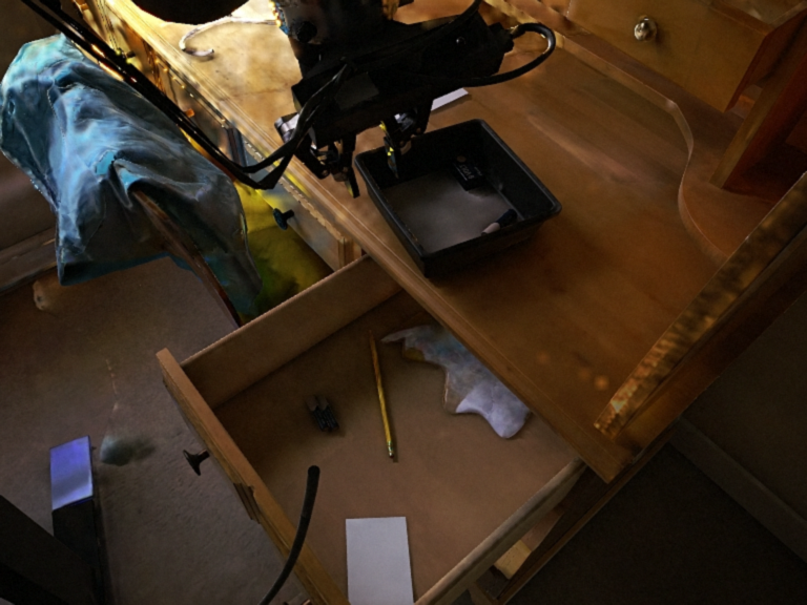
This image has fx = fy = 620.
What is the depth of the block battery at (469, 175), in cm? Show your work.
Real size: about 4.9 cm
Endpoints: (454, 156), (479, 187)
Size in pixels = sqrt((479 - 454)^2 + (187 - 156)^2) = 40 px
Depth = focal length * real size / size in pixels = 620 * 4.9 / 40 = 76.0 cm
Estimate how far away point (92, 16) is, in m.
1.14
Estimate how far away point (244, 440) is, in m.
0.70
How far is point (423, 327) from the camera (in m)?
0.79
